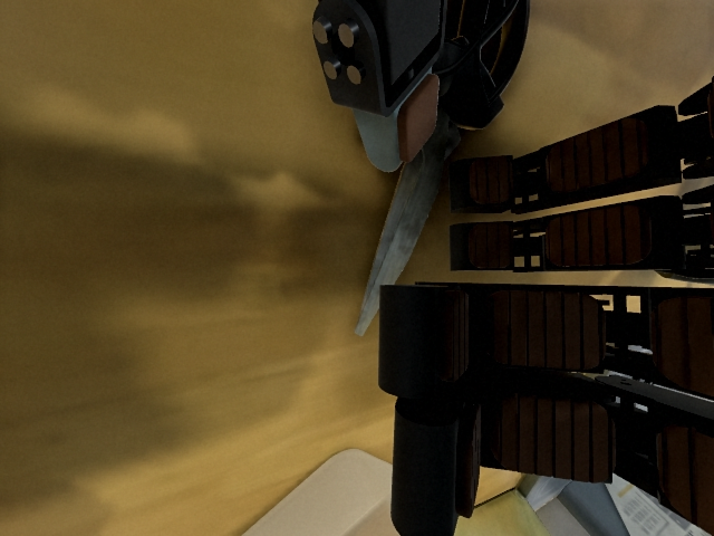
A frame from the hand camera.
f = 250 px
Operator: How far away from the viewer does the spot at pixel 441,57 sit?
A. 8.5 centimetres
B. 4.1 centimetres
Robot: A. 8.5 centimetres
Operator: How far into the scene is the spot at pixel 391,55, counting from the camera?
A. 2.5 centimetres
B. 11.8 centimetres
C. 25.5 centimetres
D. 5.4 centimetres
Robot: D. 5.4 centimetres
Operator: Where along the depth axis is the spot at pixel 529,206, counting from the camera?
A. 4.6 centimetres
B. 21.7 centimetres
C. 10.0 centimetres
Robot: C. 10.0 centimetres
